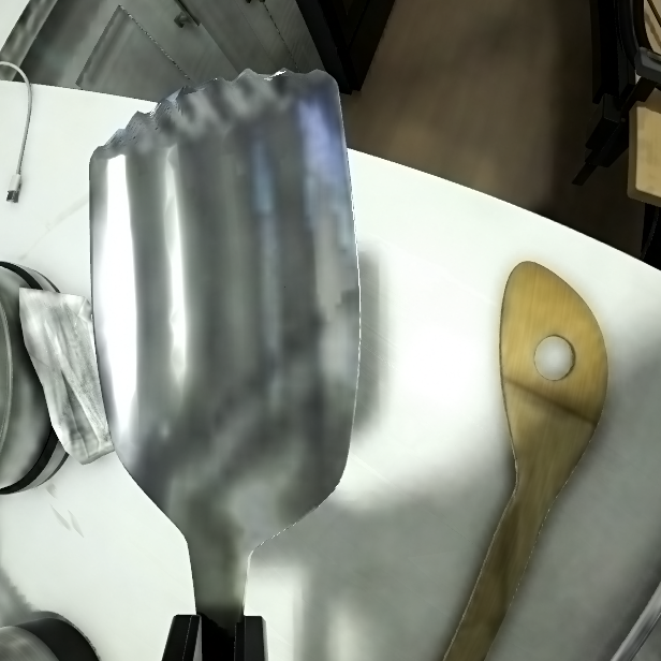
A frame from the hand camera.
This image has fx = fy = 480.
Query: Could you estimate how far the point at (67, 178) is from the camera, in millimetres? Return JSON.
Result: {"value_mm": 282}
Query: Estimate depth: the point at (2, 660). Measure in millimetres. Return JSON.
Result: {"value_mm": 180}
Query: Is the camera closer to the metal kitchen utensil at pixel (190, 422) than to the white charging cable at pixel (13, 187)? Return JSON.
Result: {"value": true}
